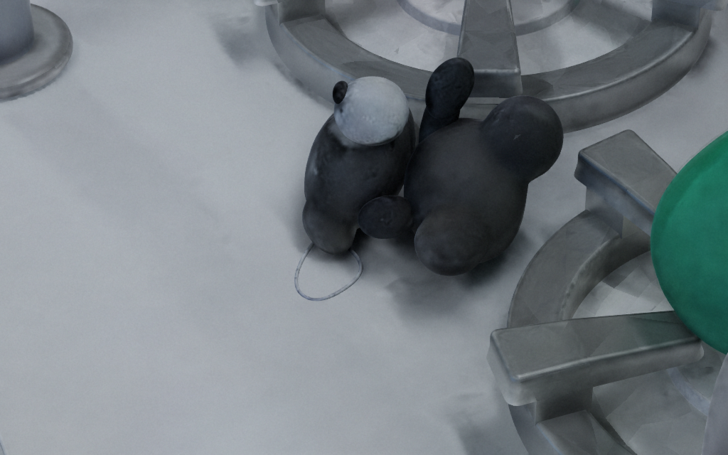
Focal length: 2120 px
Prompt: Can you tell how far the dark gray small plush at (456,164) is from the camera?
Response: Approx. 20.4 inches

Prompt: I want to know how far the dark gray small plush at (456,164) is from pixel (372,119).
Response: Approx. 0.9 inches

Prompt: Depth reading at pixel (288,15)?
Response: Approx. 23.5 inches

